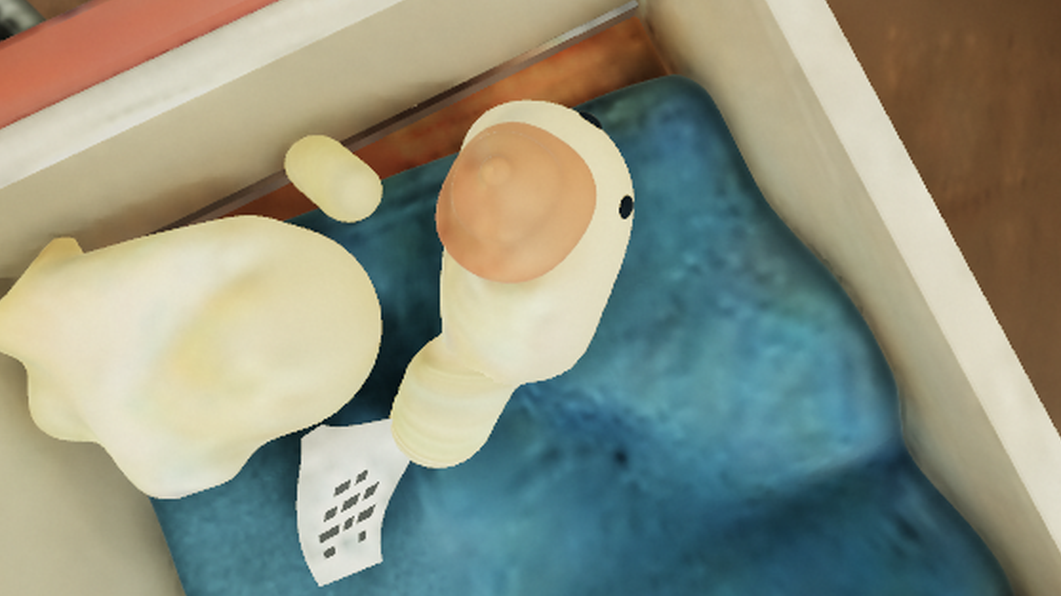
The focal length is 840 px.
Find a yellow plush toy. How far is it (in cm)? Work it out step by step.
Pixel: (216, 341)
Endpoints: (38, 425), (330, 240)
Span in the image = √((330 − 38)² + (425 − 240)²) = 346 px
True span ≈ 4.1 cm
Depth = focal length × true span ÷ span in the image = 840 × 4.1 ÷ 346 = 10.0 cm
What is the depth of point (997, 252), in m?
0.177
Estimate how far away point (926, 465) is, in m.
0.116
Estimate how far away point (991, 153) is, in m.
0.179
